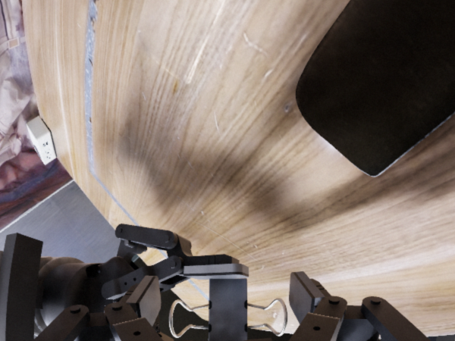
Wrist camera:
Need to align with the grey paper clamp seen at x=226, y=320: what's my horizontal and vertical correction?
right: 0.002 m and down: 0.026 m
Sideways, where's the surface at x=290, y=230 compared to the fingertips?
right: 0.059 m
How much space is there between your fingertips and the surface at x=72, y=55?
0.336 m
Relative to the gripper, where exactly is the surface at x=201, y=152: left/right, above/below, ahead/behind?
left: 0.020 m, up: 0.087 m and forward: 0.093 m
